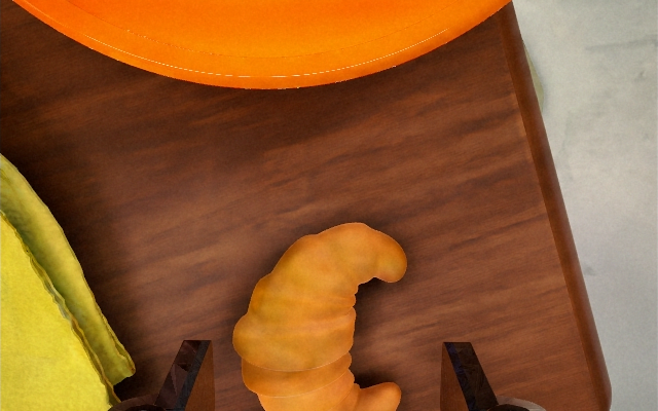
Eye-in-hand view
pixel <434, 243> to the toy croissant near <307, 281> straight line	4.1 centimetres
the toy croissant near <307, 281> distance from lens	17.9 centimetres
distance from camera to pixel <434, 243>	19.7 centimetres
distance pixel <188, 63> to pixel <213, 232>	6.6 centimetres
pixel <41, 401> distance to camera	19.0 centimetres
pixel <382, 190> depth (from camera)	19.3 centimetres
